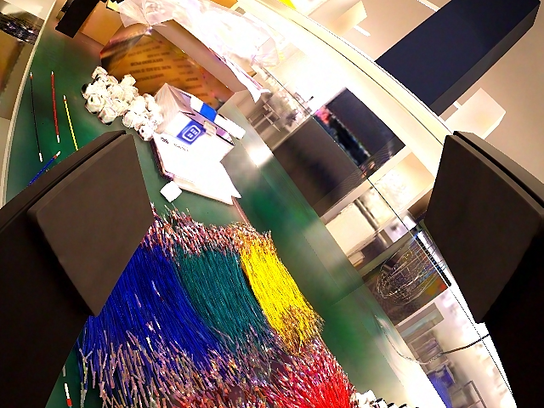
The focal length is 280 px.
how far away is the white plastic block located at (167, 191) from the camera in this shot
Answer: Approx. 413 mm.
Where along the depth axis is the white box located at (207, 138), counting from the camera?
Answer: Approx. 584 mm.
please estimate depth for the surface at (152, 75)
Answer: Approx. 528 mm.
